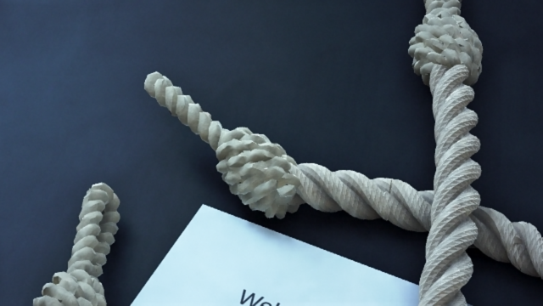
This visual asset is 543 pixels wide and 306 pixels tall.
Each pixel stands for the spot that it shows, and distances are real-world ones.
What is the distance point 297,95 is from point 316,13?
3.8 centimetres

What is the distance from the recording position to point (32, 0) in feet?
1.31

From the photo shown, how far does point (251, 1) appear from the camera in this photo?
397 millimetres

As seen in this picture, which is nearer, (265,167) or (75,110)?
(265,167)

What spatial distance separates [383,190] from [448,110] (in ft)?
0.10

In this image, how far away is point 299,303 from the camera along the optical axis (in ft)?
1.02

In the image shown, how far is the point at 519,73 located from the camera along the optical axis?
1.220ft

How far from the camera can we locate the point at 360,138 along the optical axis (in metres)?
0.35

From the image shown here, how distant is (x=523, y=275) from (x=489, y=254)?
0.01m

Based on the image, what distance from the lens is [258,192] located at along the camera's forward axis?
320 millimetres

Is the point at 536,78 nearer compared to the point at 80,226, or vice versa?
the point at 80,226

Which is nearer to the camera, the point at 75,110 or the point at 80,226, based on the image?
the point at 80,226

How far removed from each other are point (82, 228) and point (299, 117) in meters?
0.08

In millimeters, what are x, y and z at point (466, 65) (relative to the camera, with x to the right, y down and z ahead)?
(56, -25, 354)

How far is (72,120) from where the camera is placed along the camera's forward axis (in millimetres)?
361

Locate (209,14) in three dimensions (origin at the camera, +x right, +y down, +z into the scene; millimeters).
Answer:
(-20, -44, 393)

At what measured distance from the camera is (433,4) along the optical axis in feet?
1.24

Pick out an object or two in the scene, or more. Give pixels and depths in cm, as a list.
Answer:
- beige rope (454, 55): 35.4 cm
